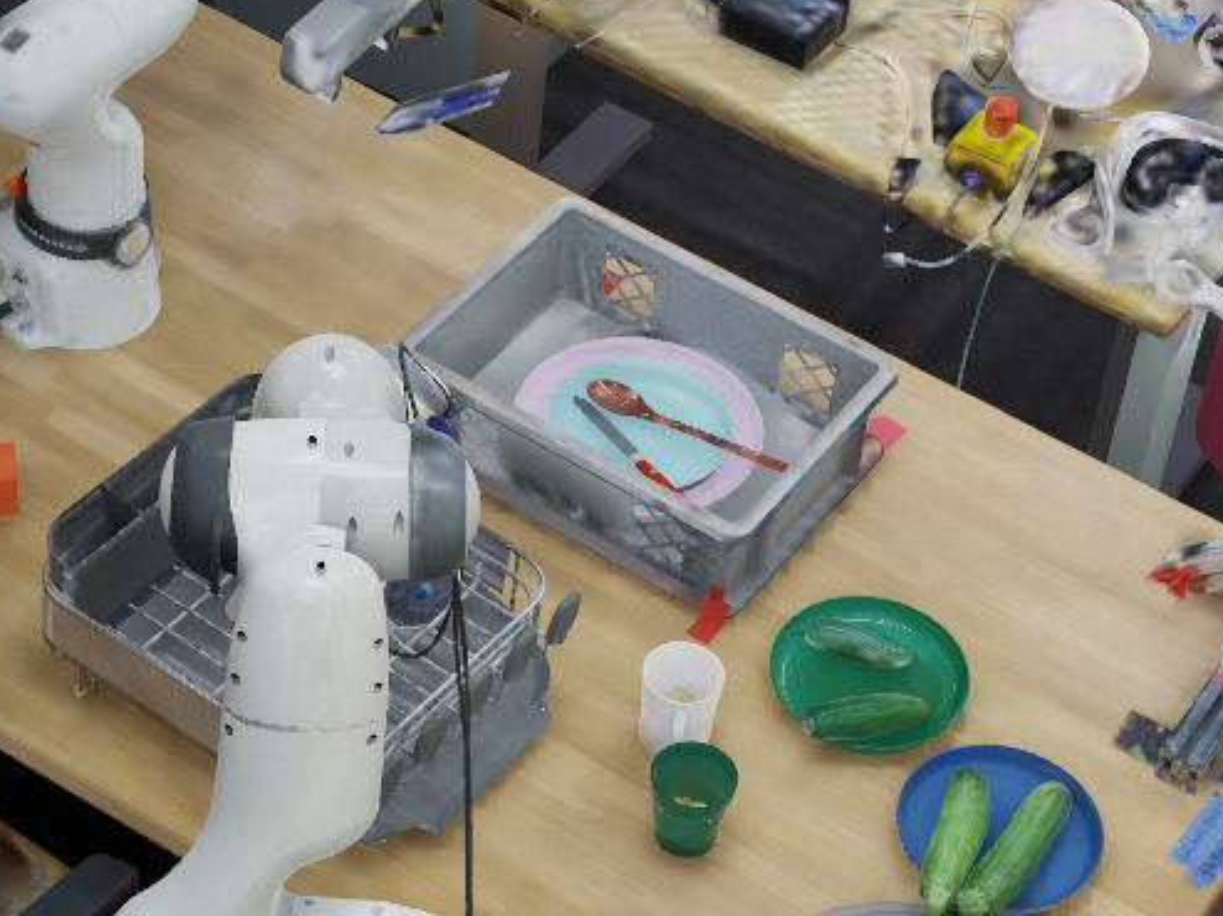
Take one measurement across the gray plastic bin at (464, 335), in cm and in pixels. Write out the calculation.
Actual size ≈ 42.3 cm
Edges: (450, 294), (836, 507)
Apparent size = sqrt((836 - 450)^2 + (507 - 294)^2) = 441 px
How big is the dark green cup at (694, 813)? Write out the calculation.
Actual size ≈ 10.2 cm
Edges: (694, 740), (694, 859)
Apparent size = 859 - 740 = 119 px
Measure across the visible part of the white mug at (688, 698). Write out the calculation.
Actual size ≈ 6.8 cm
Edges: (641, 696), (717, 700)
Apparent size = sqrt((717 - 641)^2 + (700 - 696)^2) = 76 px
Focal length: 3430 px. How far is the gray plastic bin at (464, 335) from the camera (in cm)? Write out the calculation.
Depth = focal length * actual size / apparent size = 3430 * 42.3 / 441 = 329.0 cm
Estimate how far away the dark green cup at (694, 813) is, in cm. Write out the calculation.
Depth = focal length * actual size / apparent size = 3430 * 10.2 / 119 = 294.0 cm
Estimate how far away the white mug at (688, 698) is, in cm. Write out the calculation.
Depth = focal length * actual size / apparent size = 3430 * 6.8 / 76 = 306.9 cm
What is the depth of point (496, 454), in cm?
324.9
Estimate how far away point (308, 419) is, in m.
2.373
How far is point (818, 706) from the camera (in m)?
3.046
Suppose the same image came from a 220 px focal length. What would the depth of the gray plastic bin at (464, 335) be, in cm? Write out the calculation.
Depth = focal length * actual size / apparent size = 220 * 42.3 / 441 = 21.1 cm
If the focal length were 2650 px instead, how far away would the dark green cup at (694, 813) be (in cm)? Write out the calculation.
Depth = focal length * actual size / apparent size = 2650 * 10.2 / 119 = 227.1 cm
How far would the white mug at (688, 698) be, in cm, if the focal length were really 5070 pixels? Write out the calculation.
Depth = focal length * actual size / apparent size = 5070 * 6.8 / 76 = 453.6 cm
